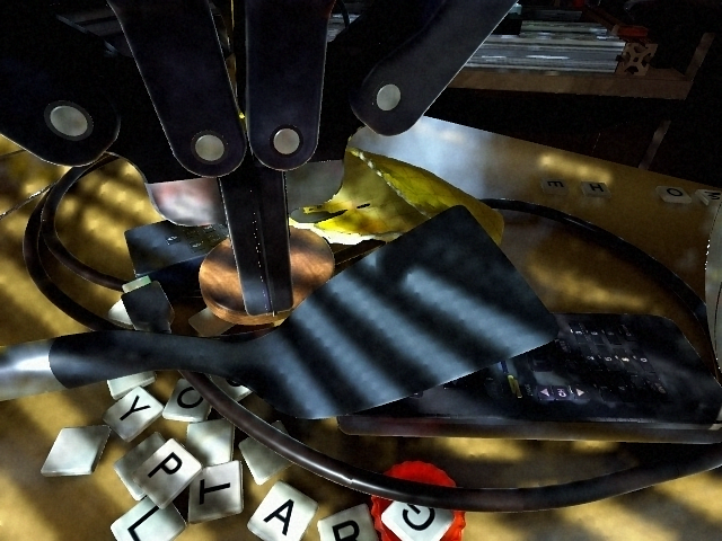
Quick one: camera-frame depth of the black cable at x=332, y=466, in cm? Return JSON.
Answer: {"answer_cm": 15.2}
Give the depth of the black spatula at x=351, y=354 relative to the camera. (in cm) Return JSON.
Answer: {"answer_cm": 16.8}
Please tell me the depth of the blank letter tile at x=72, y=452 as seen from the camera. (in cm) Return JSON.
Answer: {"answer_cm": 16.4}
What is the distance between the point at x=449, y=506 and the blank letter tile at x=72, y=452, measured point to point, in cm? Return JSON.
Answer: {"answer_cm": 14.5}
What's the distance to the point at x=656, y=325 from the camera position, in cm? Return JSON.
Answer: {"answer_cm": 19.1}
